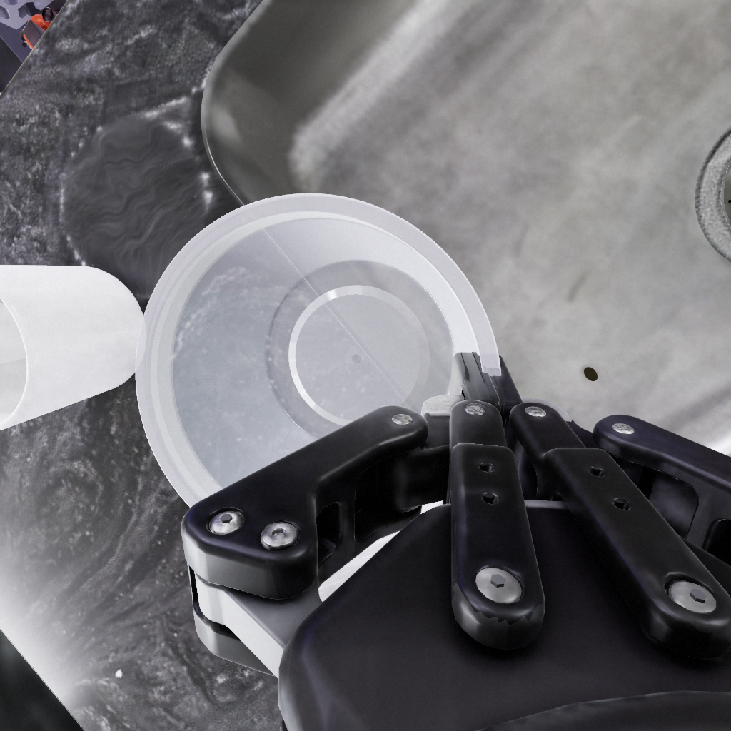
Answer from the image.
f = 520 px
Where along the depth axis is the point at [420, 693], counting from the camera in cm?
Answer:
6.3 cm
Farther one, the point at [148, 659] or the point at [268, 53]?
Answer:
The point at [148, 659]
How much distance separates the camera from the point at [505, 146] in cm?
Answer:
37.7 cm
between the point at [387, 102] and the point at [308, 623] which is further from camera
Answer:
The point at [387, 102]
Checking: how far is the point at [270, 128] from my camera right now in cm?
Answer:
35.8 cm
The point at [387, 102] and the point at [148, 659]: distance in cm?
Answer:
43.8 cm
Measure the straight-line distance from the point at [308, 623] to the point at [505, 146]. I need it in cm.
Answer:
37.7 cm
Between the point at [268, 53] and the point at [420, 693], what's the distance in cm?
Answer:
32.6 cm
